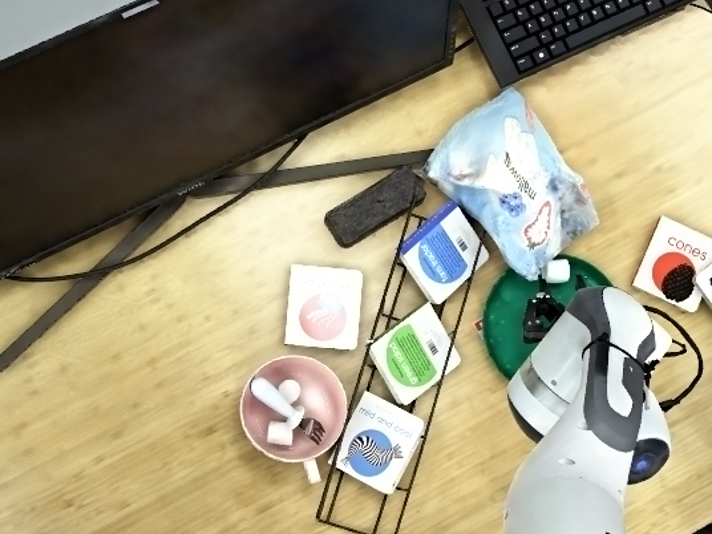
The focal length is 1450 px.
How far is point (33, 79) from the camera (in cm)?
135.7
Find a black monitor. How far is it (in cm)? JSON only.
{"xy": [60, 144], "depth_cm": 148.8}
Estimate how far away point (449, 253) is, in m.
1.807
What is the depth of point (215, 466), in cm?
177.2
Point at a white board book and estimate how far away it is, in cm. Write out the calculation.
Position in the image: (384, 427)
Endpoints: (359, 479), (397, 406)
Span in the image = sqrt((397 - 359)^2 + (479 - 406)^2) = 82 px
Real span ≈ 9.9 cm
Depth = focal length * real span / span in the image = 1450 * 9.9 / 82 = 175.1 cm
